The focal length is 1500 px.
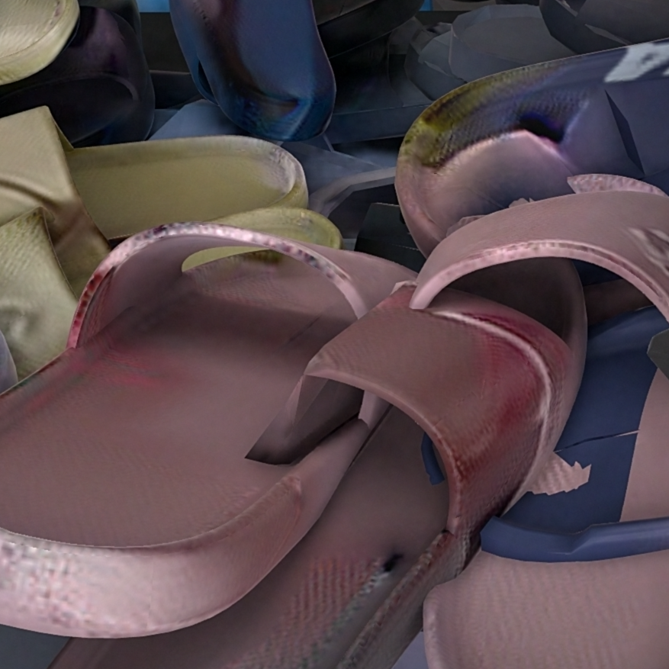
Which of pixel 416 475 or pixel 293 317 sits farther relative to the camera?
pixel 293 317

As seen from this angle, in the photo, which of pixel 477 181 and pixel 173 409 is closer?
pixel 173 409

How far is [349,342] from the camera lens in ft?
1.39

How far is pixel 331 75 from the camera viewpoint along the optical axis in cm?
83.1

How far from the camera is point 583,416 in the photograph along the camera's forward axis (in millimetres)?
453

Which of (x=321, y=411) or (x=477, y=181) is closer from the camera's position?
(x=321, y=411)

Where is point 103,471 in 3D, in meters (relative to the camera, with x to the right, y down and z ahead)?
(-0.064, 0.038, 0.416)

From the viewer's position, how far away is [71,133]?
946 mm

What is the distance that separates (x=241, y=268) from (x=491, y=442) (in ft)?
0.65

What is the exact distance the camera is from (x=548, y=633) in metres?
0.39

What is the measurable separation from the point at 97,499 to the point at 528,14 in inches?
23.24

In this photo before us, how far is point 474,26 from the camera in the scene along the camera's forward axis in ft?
2.96

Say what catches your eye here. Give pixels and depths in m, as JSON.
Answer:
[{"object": "mauve slippers", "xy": [54, 493], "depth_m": 0.400}, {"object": "blue slipper", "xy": [249, 46], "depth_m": 0.847}]

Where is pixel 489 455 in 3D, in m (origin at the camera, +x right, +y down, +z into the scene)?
(0.042, 0.033, 0.411)

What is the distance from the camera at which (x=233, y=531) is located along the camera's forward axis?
1.252 feet

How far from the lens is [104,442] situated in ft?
1.43

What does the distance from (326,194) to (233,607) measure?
1.610 ft

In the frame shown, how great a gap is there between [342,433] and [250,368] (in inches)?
2.69
